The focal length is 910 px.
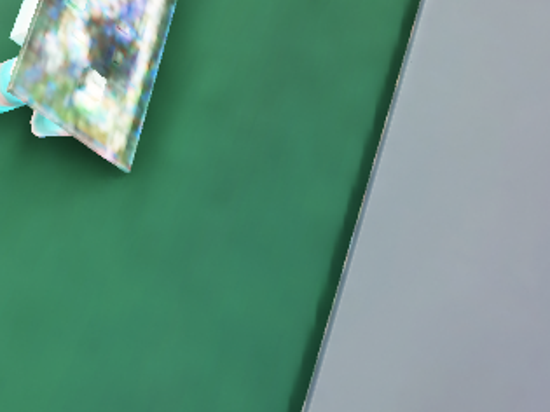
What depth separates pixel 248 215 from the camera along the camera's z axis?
18.2 cm

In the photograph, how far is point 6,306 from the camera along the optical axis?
0.571ft

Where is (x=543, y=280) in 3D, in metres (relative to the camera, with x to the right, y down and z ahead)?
(0.041, 0.011, 0.150)

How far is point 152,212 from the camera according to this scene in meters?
0.183

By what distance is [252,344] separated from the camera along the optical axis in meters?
0.171

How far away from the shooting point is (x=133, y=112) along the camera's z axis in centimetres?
18.8

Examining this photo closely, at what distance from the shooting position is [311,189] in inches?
7.27

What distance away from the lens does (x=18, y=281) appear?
0.176m

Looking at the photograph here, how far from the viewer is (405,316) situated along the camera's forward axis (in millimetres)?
148

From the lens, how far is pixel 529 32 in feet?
0.558
